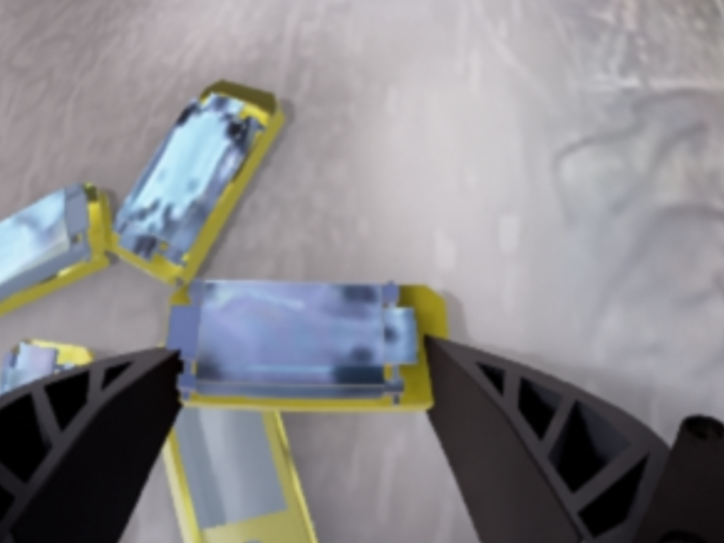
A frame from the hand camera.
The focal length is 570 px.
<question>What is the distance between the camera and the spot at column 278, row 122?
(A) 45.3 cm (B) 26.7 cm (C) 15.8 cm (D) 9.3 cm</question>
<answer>(C)</answer>
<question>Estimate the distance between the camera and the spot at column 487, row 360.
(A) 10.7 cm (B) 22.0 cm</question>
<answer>(A)</answer>
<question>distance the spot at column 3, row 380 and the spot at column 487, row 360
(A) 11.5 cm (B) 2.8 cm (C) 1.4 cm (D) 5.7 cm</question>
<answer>(A)</answer>
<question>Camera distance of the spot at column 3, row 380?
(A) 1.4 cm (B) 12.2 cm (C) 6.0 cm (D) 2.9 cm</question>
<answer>(B)</answer>
